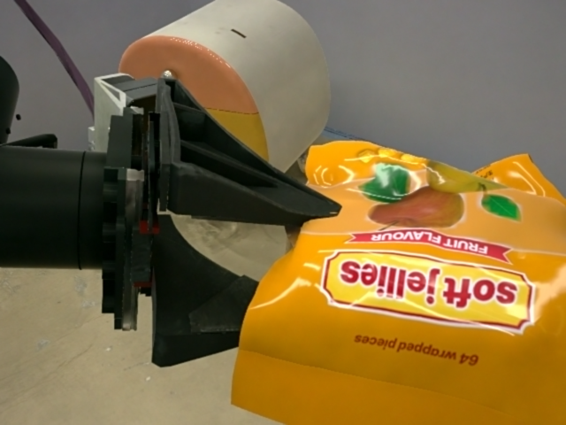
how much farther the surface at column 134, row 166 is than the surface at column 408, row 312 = 70 millimetres
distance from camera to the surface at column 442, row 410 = 211 millimetres
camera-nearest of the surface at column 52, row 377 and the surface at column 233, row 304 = The surface at column 233, row 304
